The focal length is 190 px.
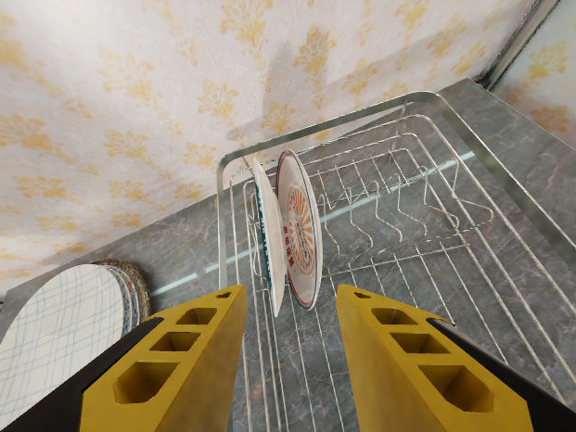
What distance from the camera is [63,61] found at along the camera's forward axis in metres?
0.178

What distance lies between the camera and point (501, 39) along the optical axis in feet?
1.093

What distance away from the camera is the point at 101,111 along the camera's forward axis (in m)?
0.220

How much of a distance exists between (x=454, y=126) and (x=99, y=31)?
1.242 ft

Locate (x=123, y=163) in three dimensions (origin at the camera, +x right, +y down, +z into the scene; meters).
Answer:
(-0.249, -0.078, 0.280)

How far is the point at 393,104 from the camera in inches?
10.04

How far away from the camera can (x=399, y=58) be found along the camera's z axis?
0.975 ft

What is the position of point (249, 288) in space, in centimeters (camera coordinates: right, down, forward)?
(-6.4, 12.0, 30.6)

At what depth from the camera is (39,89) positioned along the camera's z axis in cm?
18.8

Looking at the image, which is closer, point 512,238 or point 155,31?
point 155,31

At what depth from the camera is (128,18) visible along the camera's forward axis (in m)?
0.171

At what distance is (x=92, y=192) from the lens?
0.984ft

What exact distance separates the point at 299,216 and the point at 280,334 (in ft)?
0.587

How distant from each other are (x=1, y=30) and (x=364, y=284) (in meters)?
0.445

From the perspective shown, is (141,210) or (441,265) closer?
(441,265)

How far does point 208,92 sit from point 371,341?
0.985 ft

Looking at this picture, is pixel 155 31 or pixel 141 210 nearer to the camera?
pixel 155 31
